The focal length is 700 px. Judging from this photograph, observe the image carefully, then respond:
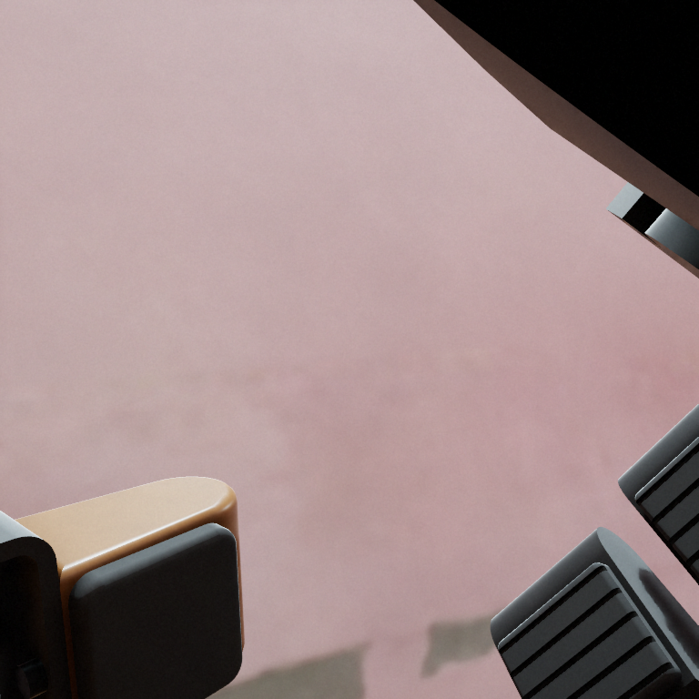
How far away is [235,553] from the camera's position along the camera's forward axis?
0.090m

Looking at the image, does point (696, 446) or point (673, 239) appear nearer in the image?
point (673, 239)

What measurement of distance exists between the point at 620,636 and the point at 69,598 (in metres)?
0.068

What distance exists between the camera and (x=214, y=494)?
96 millimetres

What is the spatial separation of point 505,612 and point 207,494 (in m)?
0.050

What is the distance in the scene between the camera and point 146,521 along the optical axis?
0.289 feet

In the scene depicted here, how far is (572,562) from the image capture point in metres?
0.103

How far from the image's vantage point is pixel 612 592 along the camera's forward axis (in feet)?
0.311

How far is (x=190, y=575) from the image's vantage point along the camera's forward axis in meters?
0.085

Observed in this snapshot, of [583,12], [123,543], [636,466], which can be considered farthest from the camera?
[636,466]

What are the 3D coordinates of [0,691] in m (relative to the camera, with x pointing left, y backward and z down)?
(0.044, -0.090, 0.043)

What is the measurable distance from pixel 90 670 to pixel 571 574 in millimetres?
65

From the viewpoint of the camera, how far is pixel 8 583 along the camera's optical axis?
81mm

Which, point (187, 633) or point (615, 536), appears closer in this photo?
point (187, 633)

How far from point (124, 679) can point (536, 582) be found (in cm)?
6.1

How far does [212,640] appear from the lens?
0.292 feet

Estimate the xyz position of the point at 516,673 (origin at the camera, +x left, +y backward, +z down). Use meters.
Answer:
(-0.024, -0.101, 0.046)

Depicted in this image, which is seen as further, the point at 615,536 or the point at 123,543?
the point at 615,536

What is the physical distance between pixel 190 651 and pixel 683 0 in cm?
8.5

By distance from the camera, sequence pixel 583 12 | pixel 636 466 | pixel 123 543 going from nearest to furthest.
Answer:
pixel 583 12, pixel 123 543, pixel 636 466

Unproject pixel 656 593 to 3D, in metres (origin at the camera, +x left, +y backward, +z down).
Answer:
(-0.044, -0.100, 0.035)

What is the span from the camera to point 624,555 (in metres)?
0.104
